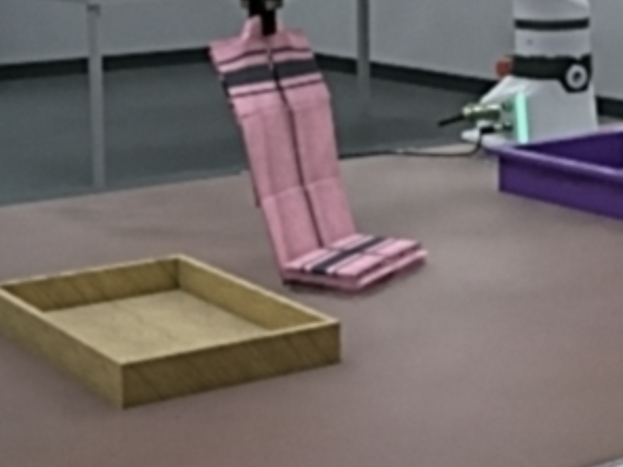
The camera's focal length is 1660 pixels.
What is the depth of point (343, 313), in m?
1.66
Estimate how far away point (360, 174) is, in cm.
238.9
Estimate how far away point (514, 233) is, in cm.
201.0
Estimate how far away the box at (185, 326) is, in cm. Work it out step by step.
Actual size ≈ 25.4 cm
Edge pixels: (29, 351), (306, 308)
Size in the image = √((306 - 29)² + (351 - 308)²) = 280 px
Distance = focal length · actual size / size in the image = 1660 · 25.4 / 280 = 150.6 cm
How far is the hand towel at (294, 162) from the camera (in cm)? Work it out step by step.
Actual size ≈ 31.1 cm
Edge pixels: (226, 38), (366, 291)
Size in the image = √((366 - 226)² + (291 - 38)²) = 289 px
Distance = focal length · actual size / size in the image = 1660 · 31.1 / 289 = 178.6 cm
